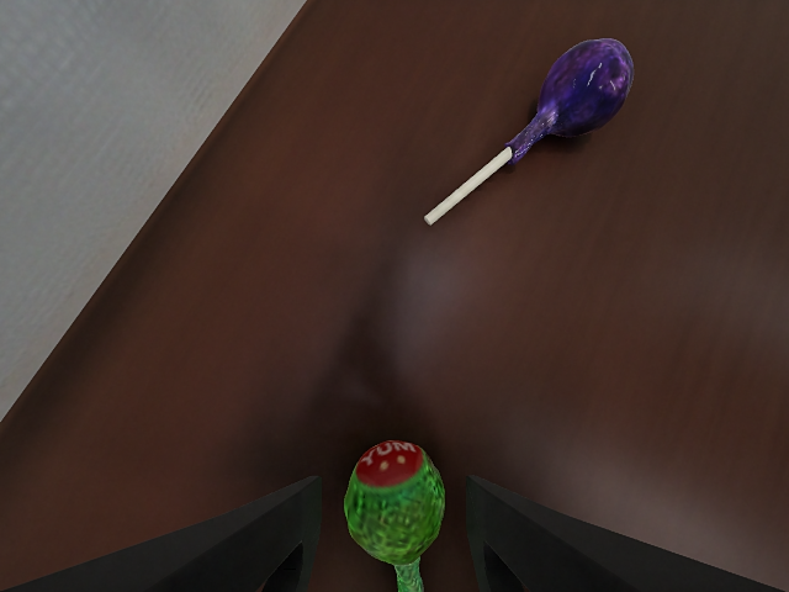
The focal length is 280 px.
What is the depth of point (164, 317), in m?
0.092
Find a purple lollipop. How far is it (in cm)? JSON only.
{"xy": [571, 85], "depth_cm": 8.3}
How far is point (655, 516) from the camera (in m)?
0.085
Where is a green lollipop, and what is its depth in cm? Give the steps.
Position in the image: (406, 498)
Opposite edges: (344, 500), (440, 527)
Apparent size = √((440 − 344)² + (527 − 500)²) = 100 px
Real size ≈ 2.4 cm
Distance from the camera = focal length × real size / apparent size = 280 × 2.4 / 100 = 6.7 cm
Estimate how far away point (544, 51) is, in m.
0.109
